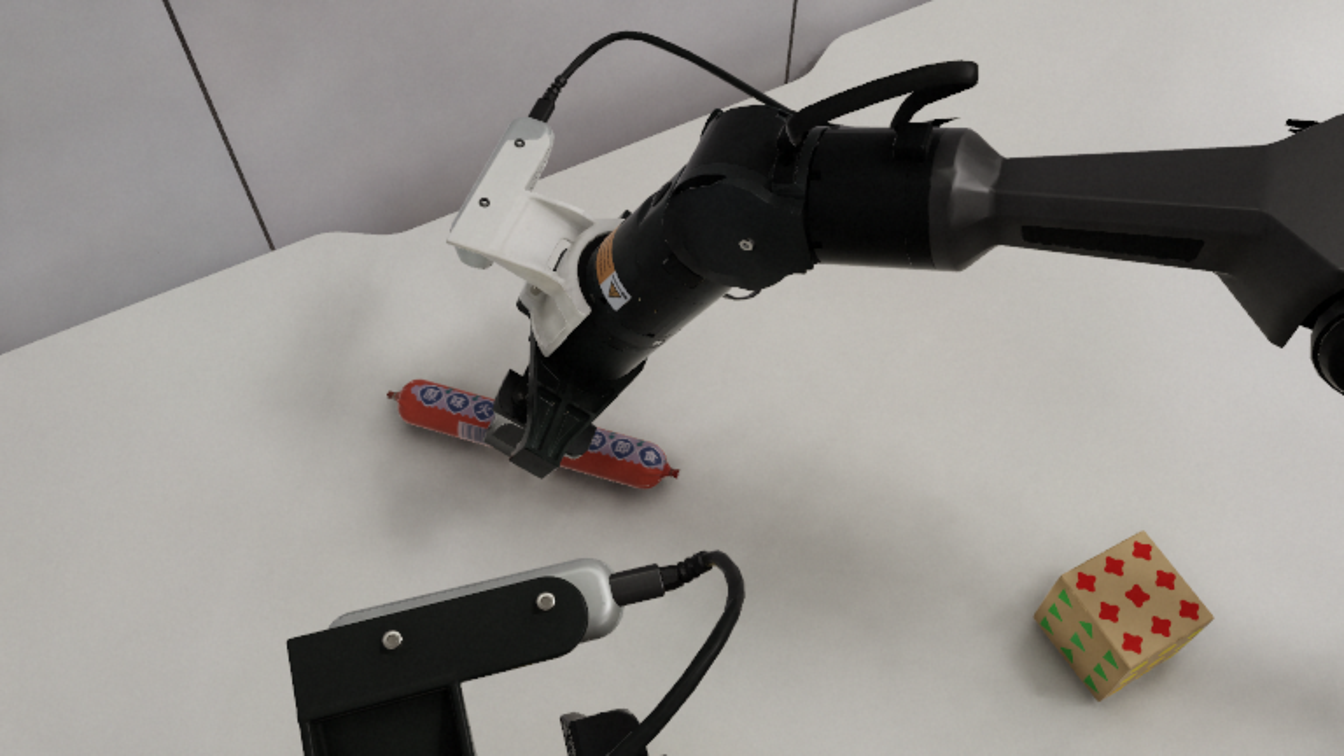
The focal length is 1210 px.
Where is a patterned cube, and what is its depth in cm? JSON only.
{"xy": [1105, 602], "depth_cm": 61.9}
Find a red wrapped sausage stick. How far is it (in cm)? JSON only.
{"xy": [443, 415], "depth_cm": 71.2}
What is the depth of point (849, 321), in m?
0.78
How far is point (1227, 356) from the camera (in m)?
0.77
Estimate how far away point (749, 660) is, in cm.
66.0
